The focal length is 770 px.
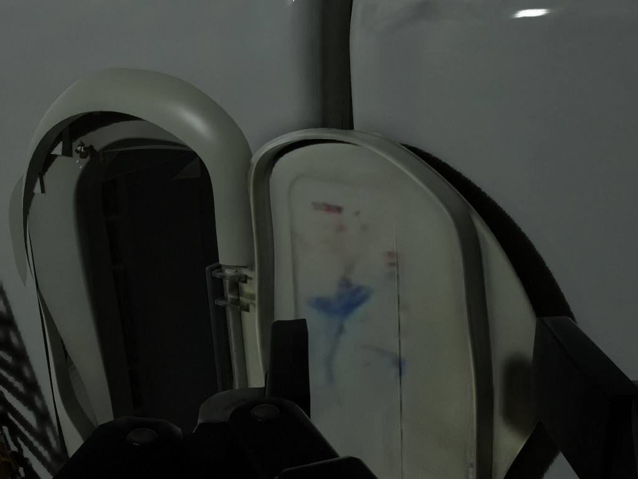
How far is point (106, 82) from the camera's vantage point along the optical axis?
28.5 cm

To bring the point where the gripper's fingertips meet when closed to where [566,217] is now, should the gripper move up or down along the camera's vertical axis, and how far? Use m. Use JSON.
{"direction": "up", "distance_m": 0.031}

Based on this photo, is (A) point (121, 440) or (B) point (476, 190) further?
(B) point (476, 190)

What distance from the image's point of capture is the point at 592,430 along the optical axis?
0.14 metres

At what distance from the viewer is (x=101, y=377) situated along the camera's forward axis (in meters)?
0.36

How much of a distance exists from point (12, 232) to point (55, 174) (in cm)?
4.0

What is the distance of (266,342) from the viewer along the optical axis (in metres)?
0.28

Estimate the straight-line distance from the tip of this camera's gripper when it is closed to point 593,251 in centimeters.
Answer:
7.9

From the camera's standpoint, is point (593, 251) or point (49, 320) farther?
point (49, 320)

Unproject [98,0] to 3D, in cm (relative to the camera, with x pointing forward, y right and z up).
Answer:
(28.5, -8.2, 8.8)

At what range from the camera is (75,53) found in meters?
0.30

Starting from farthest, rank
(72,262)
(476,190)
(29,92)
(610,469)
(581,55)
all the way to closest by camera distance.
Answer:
(72,262) > (29,92) > (476,190) > (581,55) > (610,469)

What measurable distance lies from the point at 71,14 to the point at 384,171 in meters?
0.14

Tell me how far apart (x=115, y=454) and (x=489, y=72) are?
0.516ft

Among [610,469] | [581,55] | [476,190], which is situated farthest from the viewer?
[476,190]

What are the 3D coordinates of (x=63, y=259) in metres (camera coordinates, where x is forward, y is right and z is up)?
(0.340, -0.112, -0.009)

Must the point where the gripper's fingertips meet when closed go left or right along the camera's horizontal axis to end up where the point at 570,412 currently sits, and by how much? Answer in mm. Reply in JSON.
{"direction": "right", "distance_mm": 26}

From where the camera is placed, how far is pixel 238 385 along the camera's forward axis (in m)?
0.30

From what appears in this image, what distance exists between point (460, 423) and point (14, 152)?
21.9 cm

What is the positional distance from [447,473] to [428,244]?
0.08 m

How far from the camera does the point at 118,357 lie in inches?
14.23

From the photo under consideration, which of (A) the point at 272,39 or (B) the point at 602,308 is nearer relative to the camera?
(B) the point at 602,308

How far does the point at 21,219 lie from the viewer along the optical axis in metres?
0.34

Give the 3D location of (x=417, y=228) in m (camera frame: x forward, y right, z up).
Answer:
(0.229, 0.029, 0.003)

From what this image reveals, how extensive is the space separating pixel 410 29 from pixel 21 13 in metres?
0.17

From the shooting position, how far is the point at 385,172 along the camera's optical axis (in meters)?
0.23

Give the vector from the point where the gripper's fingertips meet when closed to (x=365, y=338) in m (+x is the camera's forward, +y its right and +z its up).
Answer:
(0.084, -0.006, -0.008)
